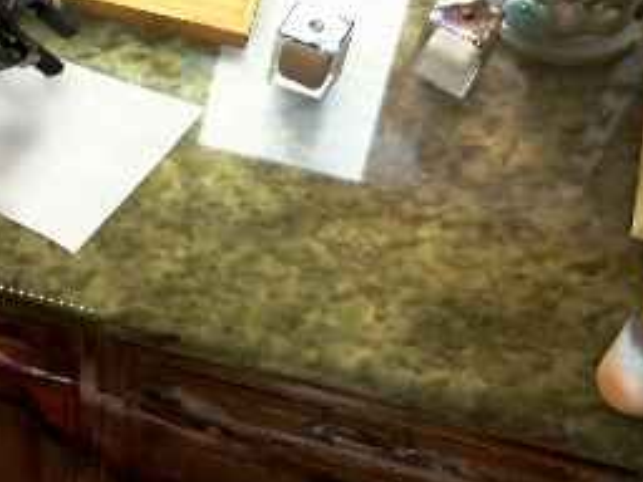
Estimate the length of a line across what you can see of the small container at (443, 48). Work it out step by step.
Physical span ≈ 6.1 cm
Opposite edges: (419, 41), (486, 62)
Span in the image = √((486 - 419)² + (62 - 41)²) = 70 px
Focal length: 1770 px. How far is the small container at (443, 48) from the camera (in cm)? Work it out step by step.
Distance from the camera = focal length × physical span / span in the image = 1770 × 6.1 / 70 = 154.2 cm
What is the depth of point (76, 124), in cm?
159.0
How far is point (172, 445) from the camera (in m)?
1.803
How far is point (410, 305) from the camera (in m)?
1.516
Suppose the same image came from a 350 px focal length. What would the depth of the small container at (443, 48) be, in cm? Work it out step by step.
Distance from the camera = focal length × physical span / span in the image = 350 × 6.1 / 70 = 30.5 cm
